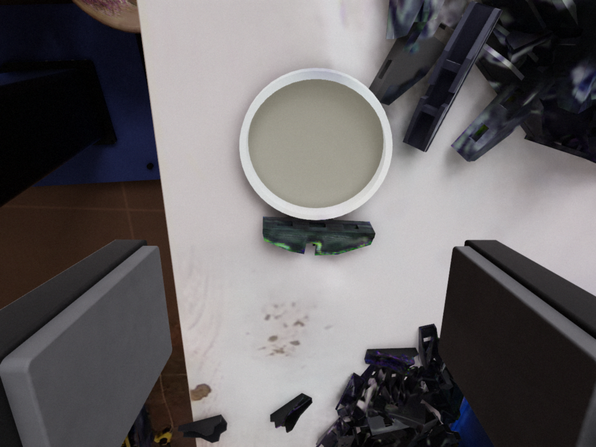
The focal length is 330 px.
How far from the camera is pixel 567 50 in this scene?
0.158 metres

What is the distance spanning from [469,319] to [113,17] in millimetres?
767

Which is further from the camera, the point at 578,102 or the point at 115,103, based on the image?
the point at 115,103

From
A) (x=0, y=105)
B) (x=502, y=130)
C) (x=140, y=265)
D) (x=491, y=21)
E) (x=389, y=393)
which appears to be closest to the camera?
(x=140, y=265)

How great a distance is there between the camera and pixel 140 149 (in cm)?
90.4

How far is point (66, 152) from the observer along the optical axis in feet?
2.271

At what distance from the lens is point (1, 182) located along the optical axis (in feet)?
1.710

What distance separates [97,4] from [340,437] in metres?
0.786

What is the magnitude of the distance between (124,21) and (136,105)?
26.1 centimetres

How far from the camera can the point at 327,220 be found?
0.752ft

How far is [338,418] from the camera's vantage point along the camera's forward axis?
0.354m

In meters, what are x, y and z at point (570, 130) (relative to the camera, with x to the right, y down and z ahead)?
(0.158, -0.054, 0.195)

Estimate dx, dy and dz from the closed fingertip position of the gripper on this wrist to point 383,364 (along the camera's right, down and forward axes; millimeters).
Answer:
(77, 112, 232)

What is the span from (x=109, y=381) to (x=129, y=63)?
930mm

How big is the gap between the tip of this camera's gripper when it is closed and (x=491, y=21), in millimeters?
163

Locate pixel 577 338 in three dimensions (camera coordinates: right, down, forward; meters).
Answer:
(0.033, 0.014, 0.040)

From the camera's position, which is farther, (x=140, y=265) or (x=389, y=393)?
(x=389, y=393)

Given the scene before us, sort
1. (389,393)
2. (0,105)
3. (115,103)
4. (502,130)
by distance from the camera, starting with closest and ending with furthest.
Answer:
(502,130), (389,393), (0,105), (115,103)

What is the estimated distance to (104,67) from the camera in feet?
2.621

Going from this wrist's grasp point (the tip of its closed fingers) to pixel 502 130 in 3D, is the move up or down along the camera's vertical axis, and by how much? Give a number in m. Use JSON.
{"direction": "up", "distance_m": 0.070}

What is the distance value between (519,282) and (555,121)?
7.58 inches

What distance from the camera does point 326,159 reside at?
0.198 meters

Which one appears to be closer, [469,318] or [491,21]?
[469,318]

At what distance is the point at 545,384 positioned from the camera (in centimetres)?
4.4

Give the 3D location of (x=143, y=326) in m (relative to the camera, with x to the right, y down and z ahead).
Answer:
(-0.029, 0.020, 0.063)

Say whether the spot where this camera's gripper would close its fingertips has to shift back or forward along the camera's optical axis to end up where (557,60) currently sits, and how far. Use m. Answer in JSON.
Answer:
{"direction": "forward", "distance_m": 0.089}

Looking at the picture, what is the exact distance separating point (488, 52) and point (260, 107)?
4.76 inches
